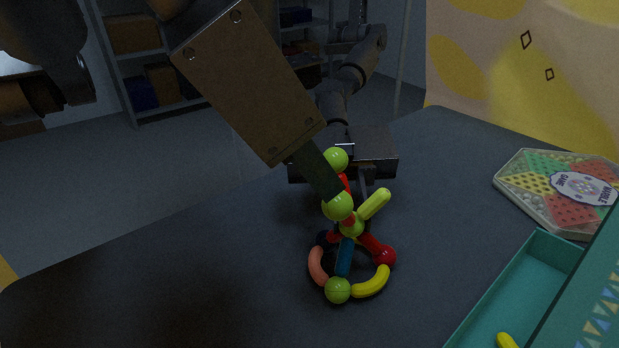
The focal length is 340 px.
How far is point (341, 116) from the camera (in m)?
0.57
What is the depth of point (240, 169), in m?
0.95
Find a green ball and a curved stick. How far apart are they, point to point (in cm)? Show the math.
Green ball: pixel (333, 293), depth: about 42.6 cm
Curved stick: pixel (315, 261), depth: about 47.2 cm
Offset across the image: about 3.5 cm
Depth offset = 47.2 - 42.6 = 4.6 cm
Straight-line distance = sqrt(offset across the image^2 + depth offset^2) = sqrt(3.5^2 + 4.6^2) = 5.8 cm
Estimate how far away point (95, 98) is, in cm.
40.4
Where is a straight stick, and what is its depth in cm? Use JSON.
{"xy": [344, 249], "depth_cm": 43.2}
